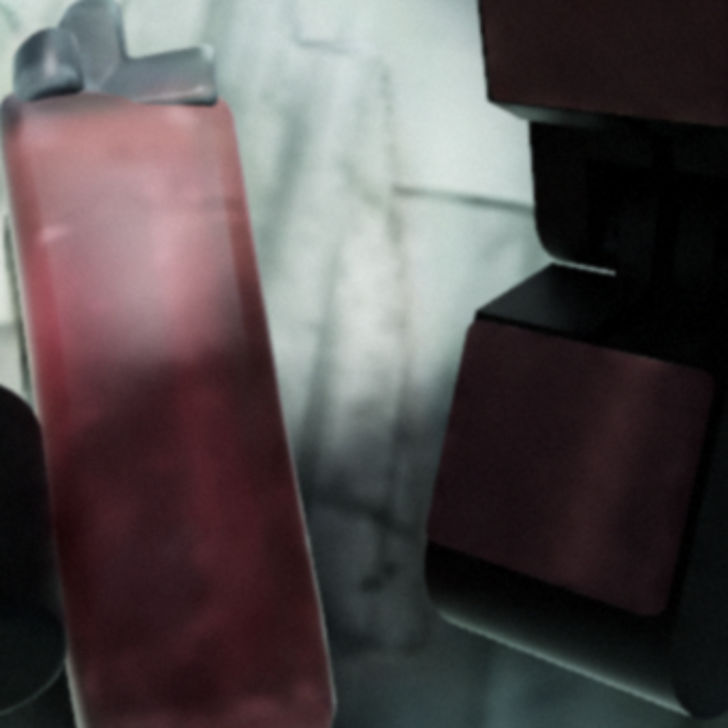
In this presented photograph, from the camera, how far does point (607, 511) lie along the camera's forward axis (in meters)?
0.142

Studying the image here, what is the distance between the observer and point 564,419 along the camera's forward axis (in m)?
0.145

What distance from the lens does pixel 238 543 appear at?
155mm

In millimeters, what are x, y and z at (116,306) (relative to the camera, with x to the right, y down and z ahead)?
(-22, -5, 168)

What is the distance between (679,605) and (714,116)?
0.036 m

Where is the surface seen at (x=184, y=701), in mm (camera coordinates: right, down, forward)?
(-14, 27, 148)

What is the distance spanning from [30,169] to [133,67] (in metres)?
0.016

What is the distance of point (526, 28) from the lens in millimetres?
145

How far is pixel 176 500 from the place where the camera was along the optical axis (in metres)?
0.157

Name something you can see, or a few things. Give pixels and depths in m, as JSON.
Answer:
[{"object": "red lighter", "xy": [161, 551], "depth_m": 0.155}]

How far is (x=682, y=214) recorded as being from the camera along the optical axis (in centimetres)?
15.0

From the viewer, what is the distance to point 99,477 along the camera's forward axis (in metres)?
0.158

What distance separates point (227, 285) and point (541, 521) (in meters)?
0.040

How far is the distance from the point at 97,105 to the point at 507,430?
58 millimetres

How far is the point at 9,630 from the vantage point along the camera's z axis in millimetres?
138
